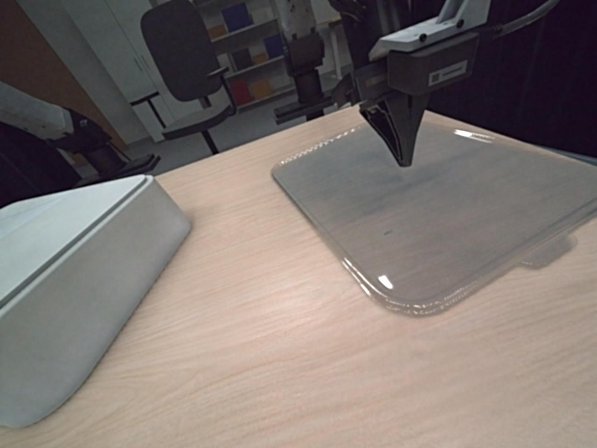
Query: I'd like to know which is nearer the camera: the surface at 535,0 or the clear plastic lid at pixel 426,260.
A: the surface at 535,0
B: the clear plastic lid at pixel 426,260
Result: B
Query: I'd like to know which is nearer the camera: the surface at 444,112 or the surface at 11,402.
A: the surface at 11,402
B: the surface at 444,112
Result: A
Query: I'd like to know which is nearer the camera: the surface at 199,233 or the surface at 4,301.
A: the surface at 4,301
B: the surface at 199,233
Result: A
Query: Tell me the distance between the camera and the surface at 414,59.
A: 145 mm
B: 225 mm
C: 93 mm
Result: A
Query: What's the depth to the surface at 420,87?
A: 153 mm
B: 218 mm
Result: A
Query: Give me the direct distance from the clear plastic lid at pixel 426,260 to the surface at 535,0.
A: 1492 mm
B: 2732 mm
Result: A
